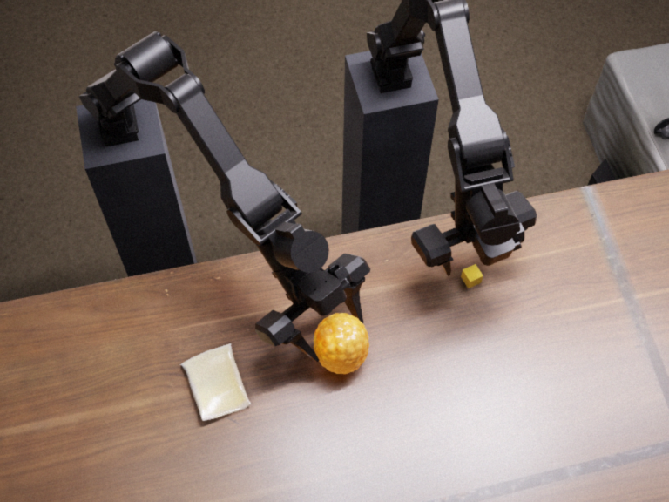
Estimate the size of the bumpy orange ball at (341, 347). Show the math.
Actual size: about 9.3 cm
Endpoints: (341, 313), (341, 373)
Apparent size = 373 - 313 = 60 px
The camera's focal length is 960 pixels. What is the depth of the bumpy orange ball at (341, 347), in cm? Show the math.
Depth = focal length * actual size / apparent size = 960 * 9.3 / 60 = 148.8 cm
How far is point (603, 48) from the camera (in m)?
2.922
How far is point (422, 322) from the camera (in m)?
1.522
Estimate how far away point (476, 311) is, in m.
1.531
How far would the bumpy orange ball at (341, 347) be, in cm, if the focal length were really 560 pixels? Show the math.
Depth = focal length * actual size / apparent size = 560 * 9.3 / 60 = 86.8 cm
